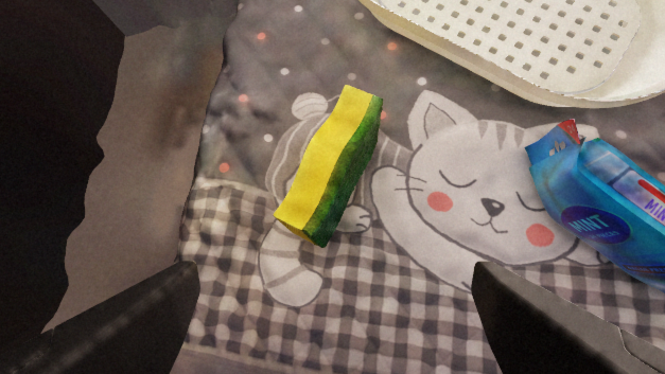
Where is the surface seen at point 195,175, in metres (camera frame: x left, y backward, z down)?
(0.124, -0.317, -0.011)

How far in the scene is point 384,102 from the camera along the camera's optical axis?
31.3cm

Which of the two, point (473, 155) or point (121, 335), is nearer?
point (121, 335)

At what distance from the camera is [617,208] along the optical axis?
0.202m

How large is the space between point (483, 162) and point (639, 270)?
124 mm

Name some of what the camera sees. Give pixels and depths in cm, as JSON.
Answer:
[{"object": "yellow sponge", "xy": [322, 162], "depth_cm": 22.0}, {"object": "blue package", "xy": [579, 185], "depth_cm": 21.4}]

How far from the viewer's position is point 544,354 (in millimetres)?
68

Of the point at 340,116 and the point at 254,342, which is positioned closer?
the point at 340,116

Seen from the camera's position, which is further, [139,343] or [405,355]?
[405,355]

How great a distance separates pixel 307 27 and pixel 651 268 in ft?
1.083

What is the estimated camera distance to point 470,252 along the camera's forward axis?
0.889 feet

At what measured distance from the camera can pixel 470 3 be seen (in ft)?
1.069

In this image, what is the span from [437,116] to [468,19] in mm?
101

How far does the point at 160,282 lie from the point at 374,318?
0.207m

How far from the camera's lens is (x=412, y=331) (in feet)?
0.847

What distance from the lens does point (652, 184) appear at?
19.8 cm

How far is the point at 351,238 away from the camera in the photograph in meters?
0.283

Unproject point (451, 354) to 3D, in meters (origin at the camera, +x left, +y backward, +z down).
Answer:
(-0.085, -0.252, 0.120)
